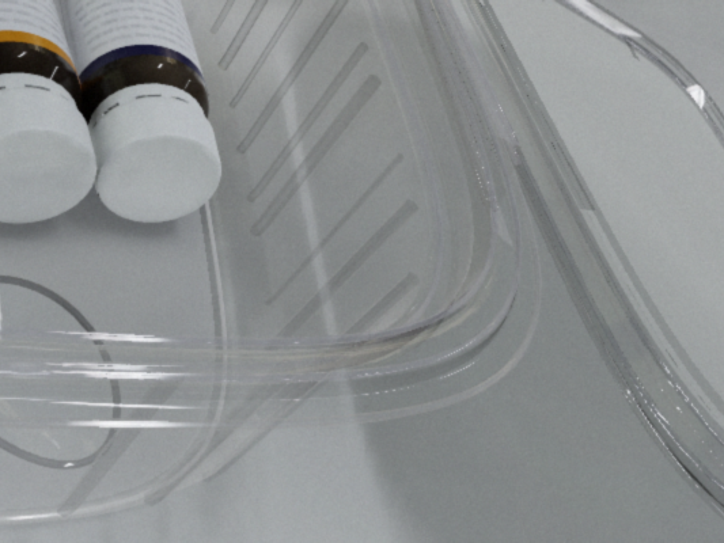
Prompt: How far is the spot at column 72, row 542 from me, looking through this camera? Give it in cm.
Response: 13.1 cm

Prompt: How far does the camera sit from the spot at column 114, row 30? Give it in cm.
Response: 16.9 cm

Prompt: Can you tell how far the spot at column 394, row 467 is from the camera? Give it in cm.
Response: 16.2 cm

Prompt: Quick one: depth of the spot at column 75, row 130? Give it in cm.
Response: 14.9 cm

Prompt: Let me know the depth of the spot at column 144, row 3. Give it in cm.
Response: 17.5 cm

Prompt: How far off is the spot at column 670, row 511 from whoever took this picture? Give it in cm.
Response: 18.3 cm

